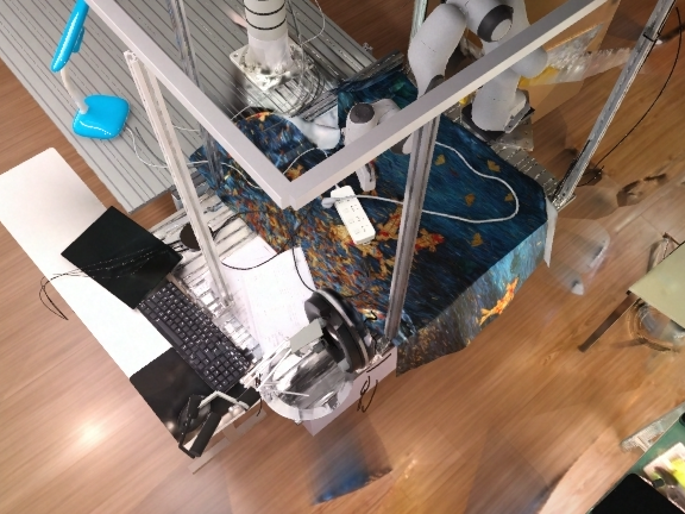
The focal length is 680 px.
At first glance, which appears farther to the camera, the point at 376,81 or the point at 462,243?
the point at 376,81

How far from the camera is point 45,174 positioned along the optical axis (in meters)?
2.299

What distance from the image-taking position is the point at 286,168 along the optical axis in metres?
2.309

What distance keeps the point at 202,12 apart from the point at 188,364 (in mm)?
1360

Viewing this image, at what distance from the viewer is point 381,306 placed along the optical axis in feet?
6.746

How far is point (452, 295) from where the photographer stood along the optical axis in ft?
6.842

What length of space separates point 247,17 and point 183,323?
1.011 metres

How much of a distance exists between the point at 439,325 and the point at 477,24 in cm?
88.4

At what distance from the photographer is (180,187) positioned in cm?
147.1

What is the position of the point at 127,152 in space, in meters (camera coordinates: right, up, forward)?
(-0.694, 0.338, 2.240)

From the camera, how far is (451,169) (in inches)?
91.29

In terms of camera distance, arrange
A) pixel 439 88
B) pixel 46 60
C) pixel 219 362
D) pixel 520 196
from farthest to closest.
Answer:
pixel 46 60 → pixel 520 196 → pixel 219 362 → pixel 439 88

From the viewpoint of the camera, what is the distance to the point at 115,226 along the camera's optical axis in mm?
2176

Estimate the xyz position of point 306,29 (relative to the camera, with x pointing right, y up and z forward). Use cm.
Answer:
(-13.4, 85.0, 253.9)

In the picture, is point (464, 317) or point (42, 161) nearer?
point (464, 317)

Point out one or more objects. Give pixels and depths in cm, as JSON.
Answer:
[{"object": "white power strip", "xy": [352, 214], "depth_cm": 219.0}, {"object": "keyboard", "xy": [183, 314], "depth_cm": 203.5}]

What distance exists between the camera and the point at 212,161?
2105 mm

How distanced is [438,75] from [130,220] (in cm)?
106.8
